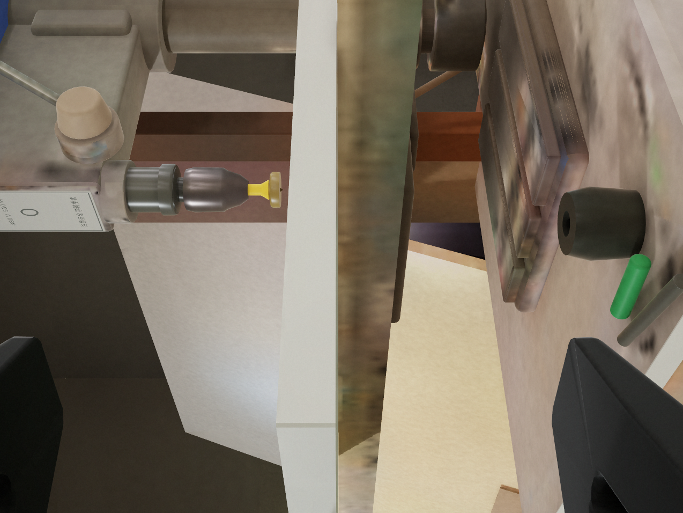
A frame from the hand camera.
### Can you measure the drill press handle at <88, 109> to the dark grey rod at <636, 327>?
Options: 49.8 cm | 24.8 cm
49.8 cm

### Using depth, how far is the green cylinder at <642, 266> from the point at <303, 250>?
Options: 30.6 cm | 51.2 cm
30.6 cm

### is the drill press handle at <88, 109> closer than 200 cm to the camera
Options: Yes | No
Yes

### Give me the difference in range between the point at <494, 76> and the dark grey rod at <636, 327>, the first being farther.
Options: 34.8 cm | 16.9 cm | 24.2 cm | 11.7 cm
34.8 cm

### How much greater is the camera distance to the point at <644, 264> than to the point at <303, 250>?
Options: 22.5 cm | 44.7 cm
22.5 cm

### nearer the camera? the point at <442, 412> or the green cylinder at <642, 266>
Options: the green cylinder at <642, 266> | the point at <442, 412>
the green cylinder at <642, 266>

